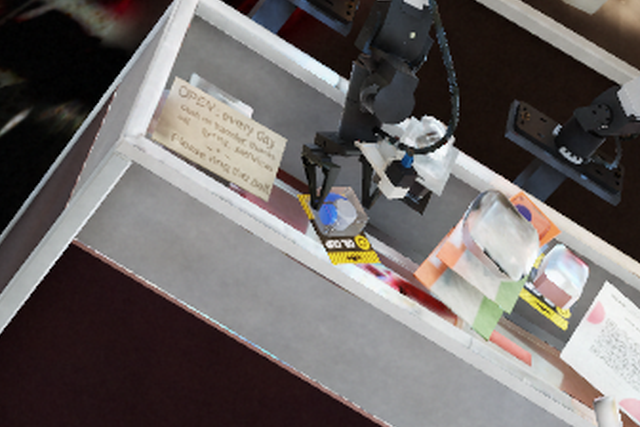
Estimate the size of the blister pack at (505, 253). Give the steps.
Physical span ≈ 11.8 cm
Opposite edges: (462, 219), (529, 272)
Span in the image = √((529 - 462)² + (272 - 219)²) = 85 px
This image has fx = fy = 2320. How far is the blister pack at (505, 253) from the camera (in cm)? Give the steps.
Depth = focal length × physical span / span in the image = 2320 × 11.8 / 85 = 322.1 cm
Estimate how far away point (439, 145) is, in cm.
303.2
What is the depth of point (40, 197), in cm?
354.1
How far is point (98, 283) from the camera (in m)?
3.219
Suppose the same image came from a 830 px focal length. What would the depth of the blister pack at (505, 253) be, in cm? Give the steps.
Depth = focal length × physical span / span in the image = 830 × 11.8 / 85 = 115.2 cm
